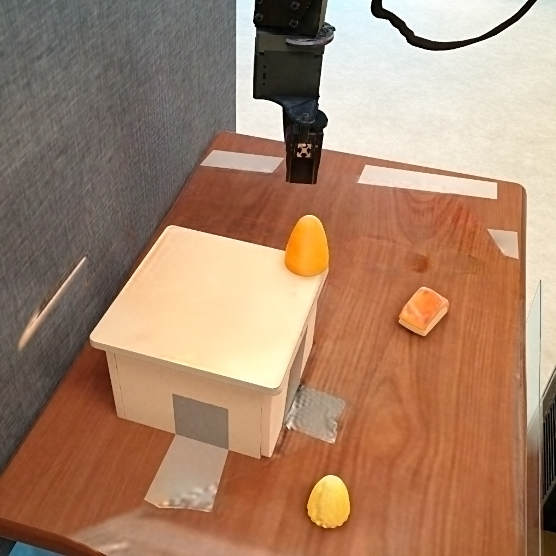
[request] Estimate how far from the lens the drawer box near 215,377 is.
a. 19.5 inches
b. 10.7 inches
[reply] a.
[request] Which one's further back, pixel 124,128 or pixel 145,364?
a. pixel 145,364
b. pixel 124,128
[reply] b.
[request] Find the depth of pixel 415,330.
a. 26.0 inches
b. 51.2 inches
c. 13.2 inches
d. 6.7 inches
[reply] a.
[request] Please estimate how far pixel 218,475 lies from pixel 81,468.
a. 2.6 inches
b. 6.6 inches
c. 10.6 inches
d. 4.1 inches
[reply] d.
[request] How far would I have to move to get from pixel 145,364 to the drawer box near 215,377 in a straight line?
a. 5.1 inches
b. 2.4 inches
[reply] b.
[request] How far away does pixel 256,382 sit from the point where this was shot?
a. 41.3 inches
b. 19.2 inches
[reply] b.
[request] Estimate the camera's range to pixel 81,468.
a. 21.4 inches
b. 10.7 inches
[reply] a.
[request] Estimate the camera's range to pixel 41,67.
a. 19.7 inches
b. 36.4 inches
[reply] a.
